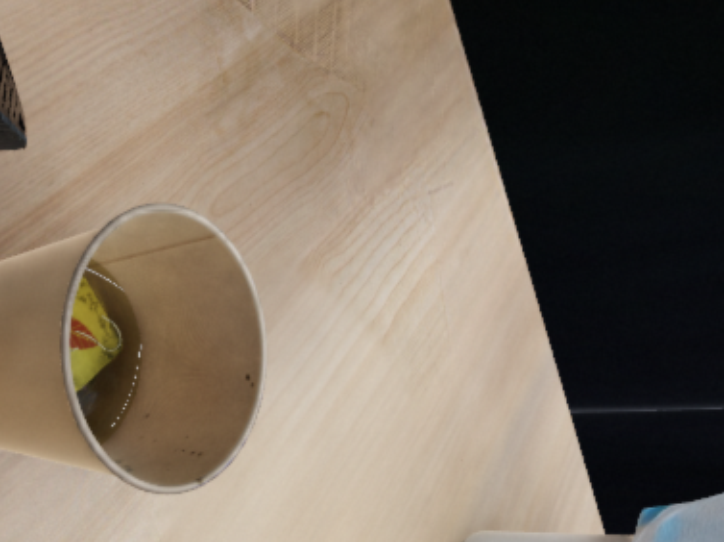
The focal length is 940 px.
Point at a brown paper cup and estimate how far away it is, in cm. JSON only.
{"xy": [198, 408], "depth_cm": 27.5}
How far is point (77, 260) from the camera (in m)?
0.22
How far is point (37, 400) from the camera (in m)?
0.23
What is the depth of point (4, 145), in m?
0.18
